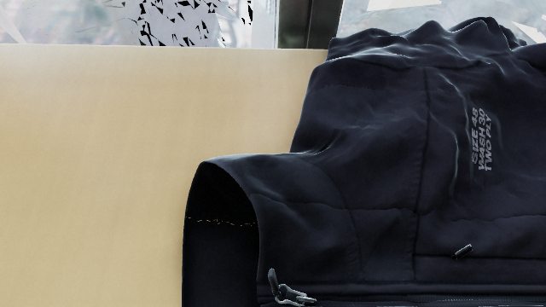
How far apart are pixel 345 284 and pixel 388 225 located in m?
0.046

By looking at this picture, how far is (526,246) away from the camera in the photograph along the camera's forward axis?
0.258 meters

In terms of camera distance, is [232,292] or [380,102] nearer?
[232,292]

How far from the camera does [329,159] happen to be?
0.262 metres

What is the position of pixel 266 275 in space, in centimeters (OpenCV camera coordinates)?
(-0.4, 7.5, 24.6)

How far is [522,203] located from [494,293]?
0.067 metres

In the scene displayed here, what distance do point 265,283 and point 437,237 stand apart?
0.375 ft

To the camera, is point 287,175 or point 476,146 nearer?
point 287,175

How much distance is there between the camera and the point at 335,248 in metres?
0.244

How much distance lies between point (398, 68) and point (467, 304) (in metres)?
0.173

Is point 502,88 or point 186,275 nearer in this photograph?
point 186,275

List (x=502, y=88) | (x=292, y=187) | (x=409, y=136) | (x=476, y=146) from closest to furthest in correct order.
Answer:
(x=292, y=187) → (x=409, y=136) → (x=476, y=146) → (x=502, y=88)

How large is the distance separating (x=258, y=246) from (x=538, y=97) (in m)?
0.251

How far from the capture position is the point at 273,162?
25.3cm

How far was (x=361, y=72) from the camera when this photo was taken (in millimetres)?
299

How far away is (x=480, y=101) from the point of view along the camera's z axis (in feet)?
1.007

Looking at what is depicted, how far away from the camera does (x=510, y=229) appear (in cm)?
25.9

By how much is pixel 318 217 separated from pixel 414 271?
0.072 m

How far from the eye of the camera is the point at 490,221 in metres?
0.269

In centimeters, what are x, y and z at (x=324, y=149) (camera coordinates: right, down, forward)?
(3.6, -0.3, 27.5)

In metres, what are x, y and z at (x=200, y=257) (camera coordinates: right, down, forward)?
(-0.049, 0.071, 0.273)

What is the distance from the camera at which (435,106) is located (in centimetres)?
28.6

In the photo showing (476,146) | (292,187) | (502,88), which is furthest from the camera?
(502,88)
